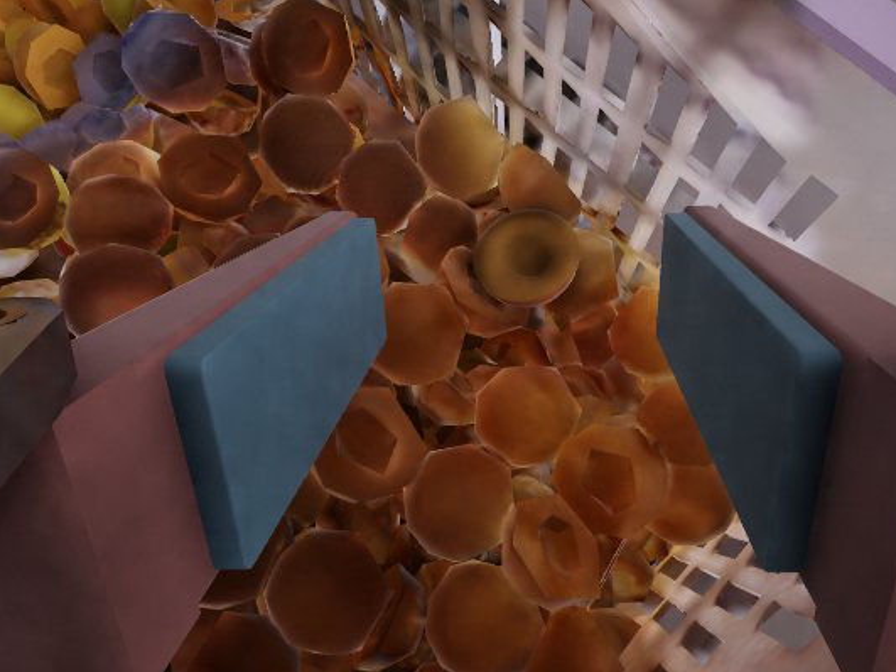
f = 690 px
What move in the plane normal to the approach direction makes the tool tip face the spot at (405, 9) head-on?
Left: 47 mm; up: 52 mm

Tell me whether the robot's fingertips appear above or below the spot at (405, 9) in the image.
Below

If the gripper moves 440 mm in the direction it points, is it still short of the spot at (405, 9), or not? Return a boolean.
False

